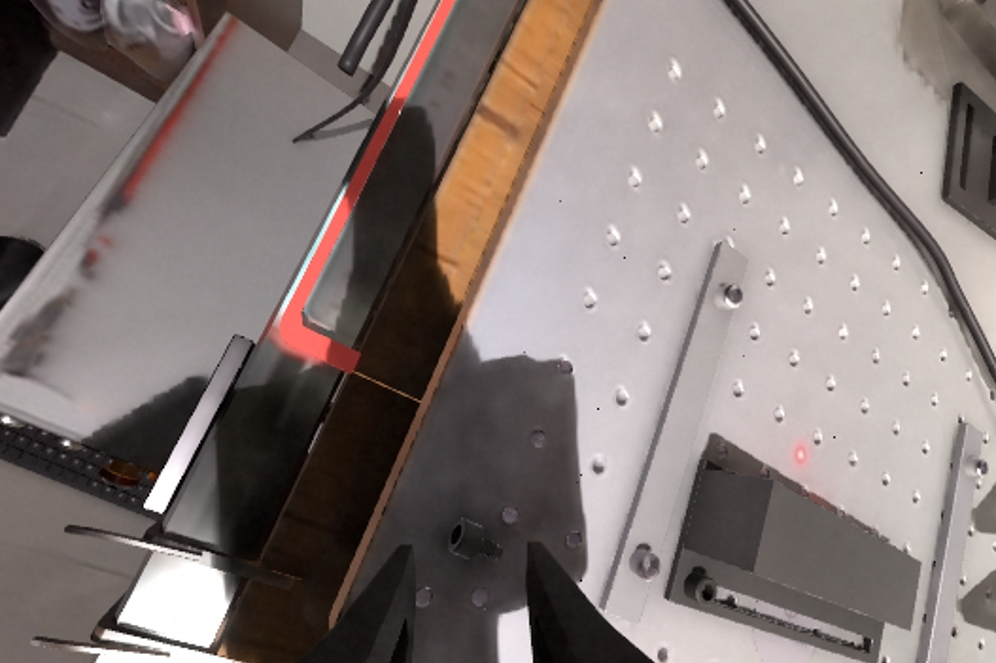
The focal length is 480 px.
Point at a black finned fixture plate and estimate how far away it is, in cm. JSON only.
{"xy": [993, 155], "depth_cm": 26.4}
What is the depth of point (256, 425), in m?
0.138
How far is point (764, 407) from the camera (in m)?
0.193
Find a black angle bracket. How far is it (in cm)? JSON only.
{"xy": [758, 529], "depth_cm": 14.7}
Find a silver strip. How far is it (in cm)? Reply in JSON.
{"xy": [677, 448], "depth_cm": 16.9}
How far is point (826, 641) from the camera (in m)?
0.193
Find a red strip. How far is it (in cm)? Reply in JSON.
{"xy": [288, 331], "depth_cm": 13.6}
